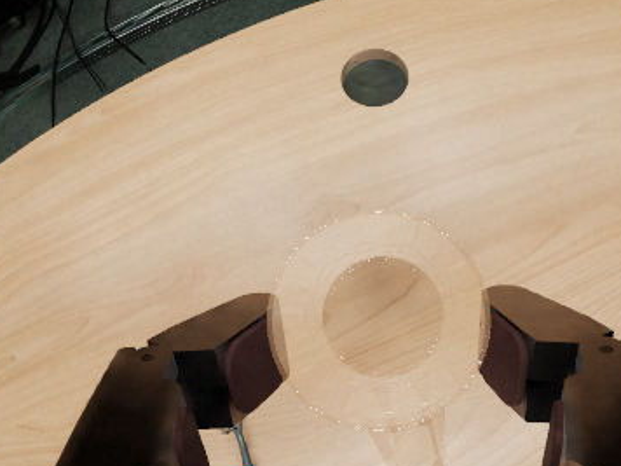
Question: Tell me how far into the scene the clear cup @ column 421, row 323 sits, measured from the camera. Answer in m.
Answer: That's 0.242m.

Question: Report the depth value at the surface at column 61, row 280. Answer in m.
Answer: It's roughly 0.351m from the lens.

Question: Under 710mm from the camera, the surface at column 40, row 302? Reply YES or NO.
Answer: YES

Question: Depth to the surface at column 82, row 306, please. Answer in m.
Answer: Maybe 0.344m.

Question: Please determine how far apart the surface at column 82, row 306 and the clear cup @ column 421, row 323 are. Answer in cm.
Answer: ~26.4cm

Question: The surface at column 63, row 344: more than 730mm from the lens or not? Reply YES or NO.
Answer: NO

